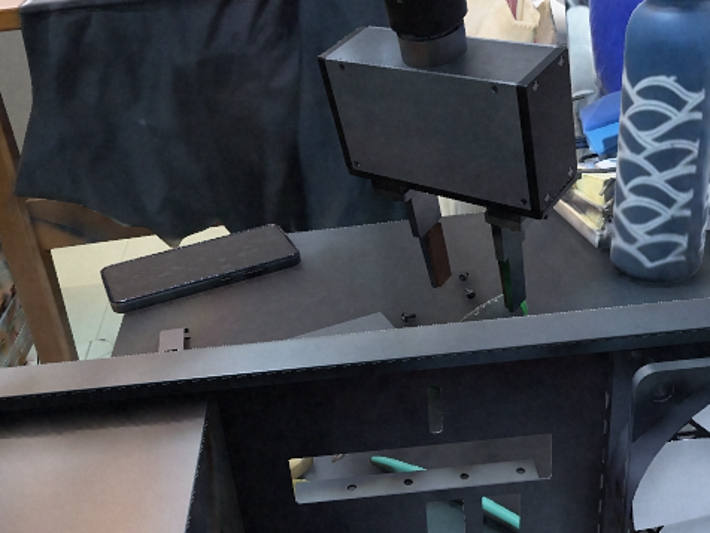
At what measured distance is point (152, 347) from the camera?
0.672m

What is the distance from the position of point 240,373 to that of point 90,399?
4.7 cm

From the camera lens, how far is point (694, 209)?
0.653 metres

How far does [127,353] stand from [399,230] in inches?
10.98

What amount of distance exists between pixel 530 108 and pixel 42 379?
0.910ft

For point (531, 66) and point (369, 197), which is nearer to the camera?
point (531, 66)

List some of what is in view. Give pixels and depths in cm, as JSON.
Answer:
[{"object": "blue bottle", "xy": [676, 48], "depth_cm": 59.4}, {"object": "phone", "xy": [206, 270], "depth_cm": 75.1}]

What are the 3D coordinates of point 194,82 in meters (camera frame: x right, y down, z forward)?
(-0.209, -0.239, 1.142)

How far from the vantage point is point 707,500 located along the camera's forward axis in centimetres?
28.6

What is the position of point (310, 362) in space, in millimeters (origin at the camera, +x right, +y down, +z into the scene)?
(-13, 29, 262)

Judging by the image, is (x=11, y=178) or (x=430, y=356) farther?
(x=11, y=178)

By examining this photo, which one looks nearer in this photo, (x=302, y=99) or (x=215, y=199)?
(x=302, y=99)

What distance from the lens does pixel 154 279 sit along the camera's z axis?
0.745 metres

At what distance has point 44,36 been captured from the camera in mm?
1112

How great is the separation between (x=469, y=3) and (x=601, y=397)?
751 mm

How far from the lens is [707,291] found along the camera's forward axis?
66.9cm

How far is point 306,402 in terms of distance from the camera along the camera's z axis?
286mm

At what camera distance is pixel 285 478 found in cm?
30.1
